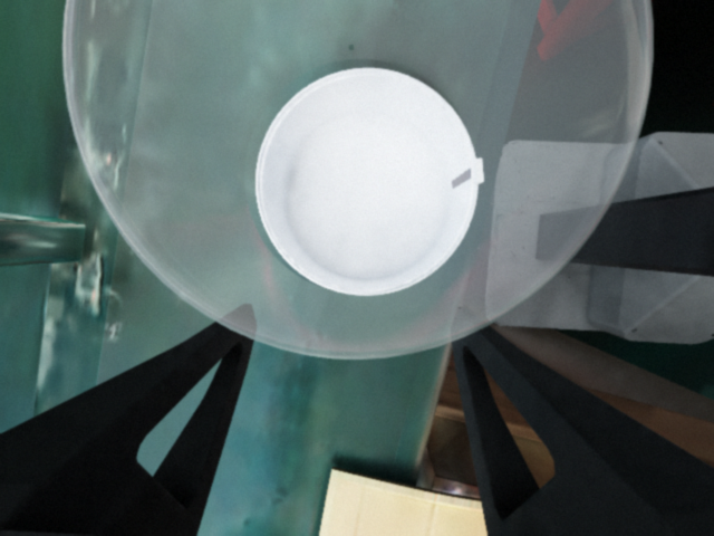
Operator: What's the left-right separation from the fingertips to the green pole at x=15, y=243 in cm? A rough figure will do.
Robot: Left by 30cm.
Operator: What's the remaining forward stroke to the green pole in cm? A rough figure will do.
Robot: 12cm.
